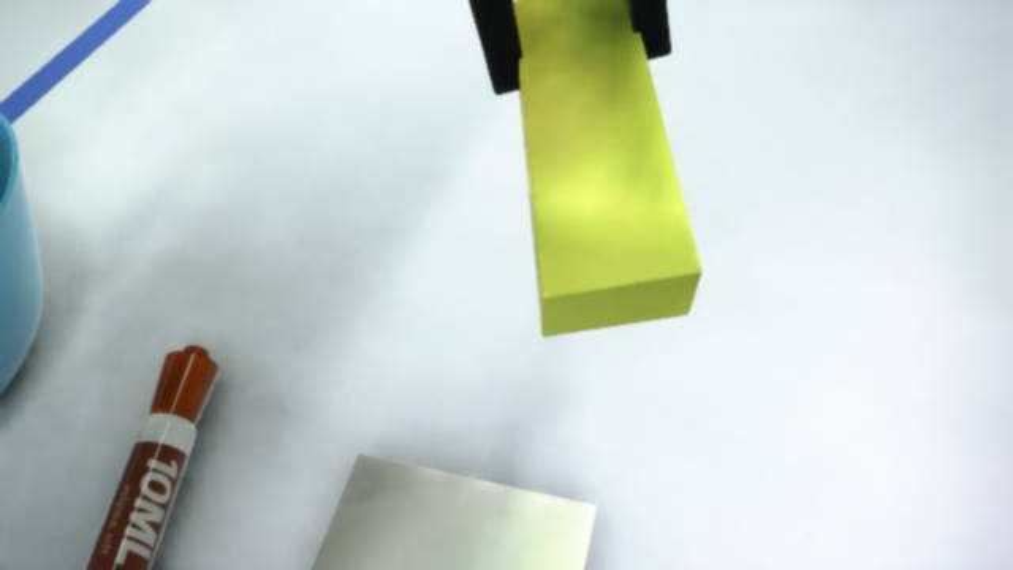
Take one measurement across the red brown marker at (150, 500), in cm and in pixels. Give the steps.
True size: about 1.7 cm
Endpoints: (117, 487), (170, 508)
Apparent size = sqrt((170 - 117)^2 + (508 - 487)^2) = 57 px
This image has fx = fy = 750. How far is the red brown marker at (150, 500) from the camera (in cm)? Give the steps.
Distance from the camera = focal length * true size / apparent size = 750 * 1.7 / 57 = 22.4 cm
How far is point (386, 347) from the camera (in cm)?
26.8
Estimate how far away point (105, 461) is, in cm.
25.9
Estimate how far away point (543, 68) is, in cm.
14.4
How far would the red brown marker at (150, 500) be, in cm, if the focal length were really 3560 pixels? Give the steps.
Distance from the camera = focal length * true size / apparent size = 3560 * 1.7 / 57 = 106.2 cm
